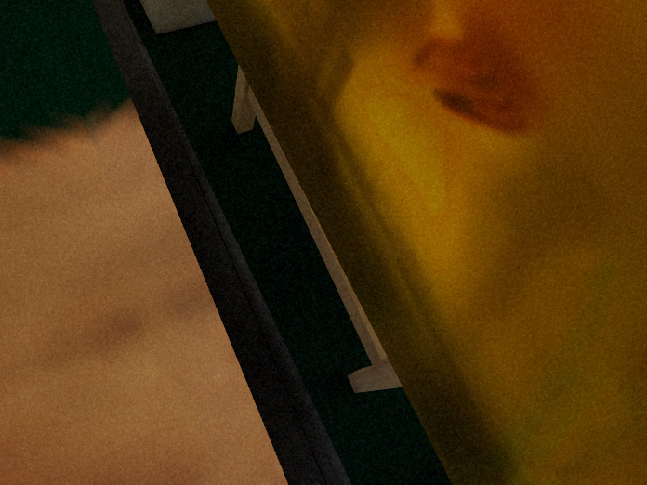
what is distance of the point at (411,97) to the camera
(Unit: cm)
=> 37.0 cm
Find the distance between the point at (434,305) and the camera. (Unit: cm)
=> 45.9 cm
The point at (579,122) — depth, in cm?
=> 25.8 cm
